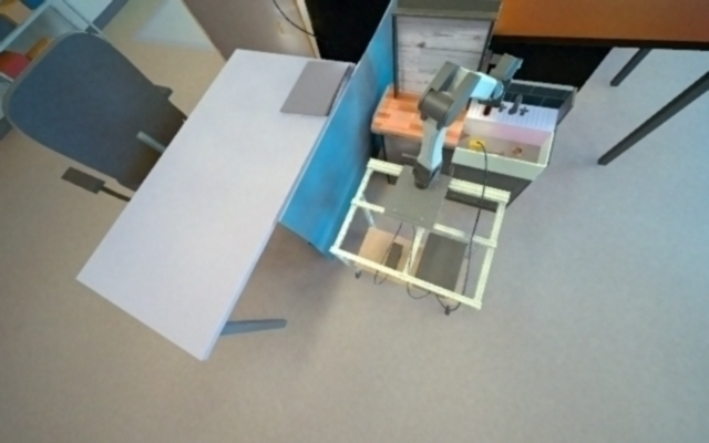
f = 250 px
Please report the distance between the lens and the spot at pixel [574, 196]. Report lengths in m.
1.40 m or so.

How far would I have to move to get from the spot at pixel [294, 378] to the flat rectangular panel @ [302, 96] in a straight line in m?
They're about 1.44 m apart.

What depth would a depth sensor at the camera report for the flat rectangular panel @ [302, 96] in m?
It's 1.07 m away.

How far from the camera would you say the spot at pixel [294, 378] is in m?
It's about 1.36 m away.

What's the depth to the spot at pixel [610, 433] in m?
I'd say 1.05 m.

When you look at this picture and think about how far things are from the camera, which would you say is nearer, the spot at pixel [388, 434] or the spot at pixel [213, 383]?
Going with the spot at pixel [388, 434].

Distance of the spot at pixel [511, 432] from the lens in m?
I'd say 1.11 m.

